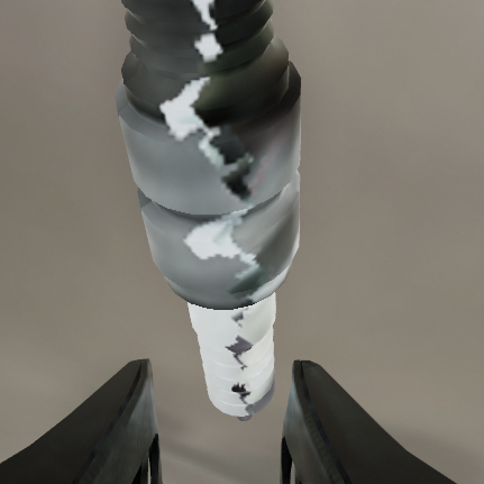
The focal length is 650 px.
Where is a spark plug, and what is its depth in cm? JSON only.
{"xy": [208, 171], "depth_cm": 6.0}
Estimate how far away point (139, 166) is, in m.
0.064
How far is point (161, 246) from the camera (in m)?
0.072
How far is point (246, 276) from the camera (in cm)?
7.2
